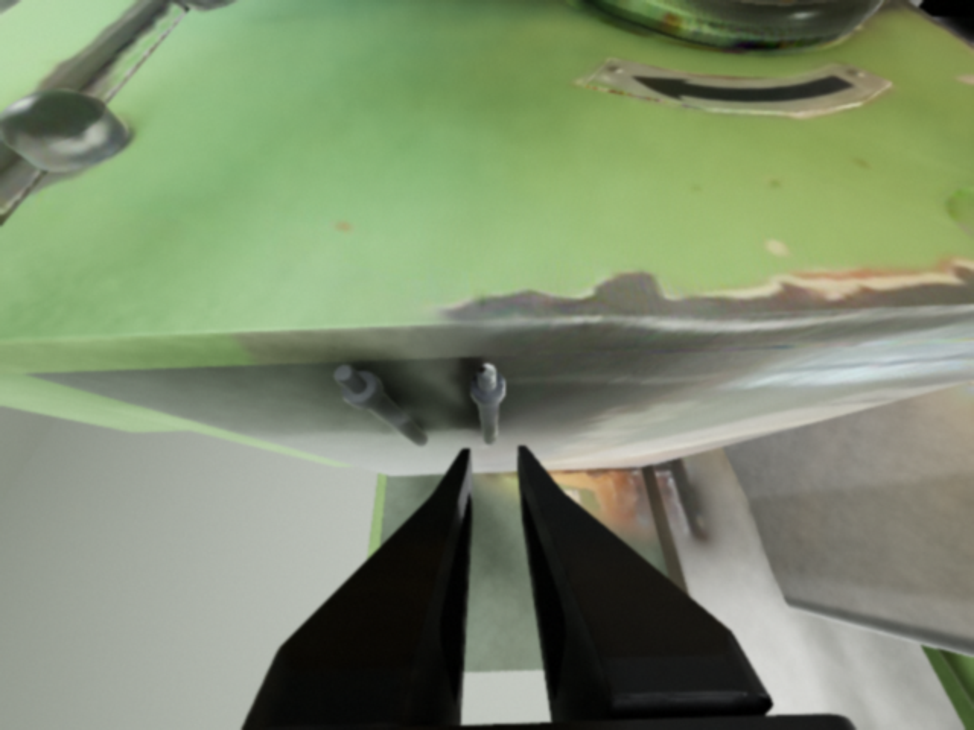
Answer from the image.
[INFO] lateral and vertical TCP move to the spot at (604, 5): Right: 0.036 m / up: 0.143 m.
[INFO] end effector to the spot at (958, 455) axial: 0.019 m.
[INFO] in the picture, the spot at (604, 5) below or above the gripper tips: Above.
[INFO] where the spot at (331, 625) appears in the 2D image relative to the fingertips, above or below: Below.
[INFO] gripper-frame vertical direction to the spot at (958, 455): Down.
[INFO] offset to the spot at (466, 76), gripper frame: Left: 0.008 m / up: 0.118 m / forward: 0.032 m.
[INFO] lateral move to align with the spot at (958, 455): Right: 0.217 m.
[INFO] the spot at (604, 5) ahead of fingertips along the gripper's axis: 0.056 m.
